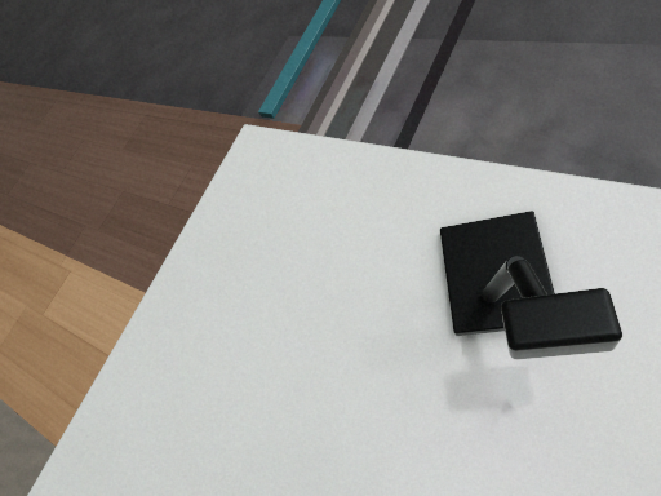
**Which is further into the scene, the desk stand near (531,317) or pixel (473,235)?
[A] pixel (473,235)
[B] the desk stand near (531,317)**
[A] pixel (473,235)

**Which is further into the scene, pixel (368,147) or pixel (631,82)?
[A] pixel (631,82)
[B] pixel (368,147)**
[A] pixel (631,82)

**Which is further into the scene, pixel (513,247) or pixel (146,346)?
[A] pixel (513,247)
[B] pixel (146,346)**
[B] pixel (146,346)

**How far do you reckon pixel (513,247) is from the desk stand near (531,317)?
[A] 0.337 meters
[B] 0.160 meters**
[B] 0.160 meters

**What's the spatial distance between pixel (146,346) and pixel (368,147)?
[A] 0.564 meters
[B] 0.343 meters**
[B] 0.343 meters

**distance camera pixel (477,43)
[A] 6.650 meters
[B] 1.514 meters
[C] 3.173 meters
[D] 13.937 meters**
[B] 1.514 meters

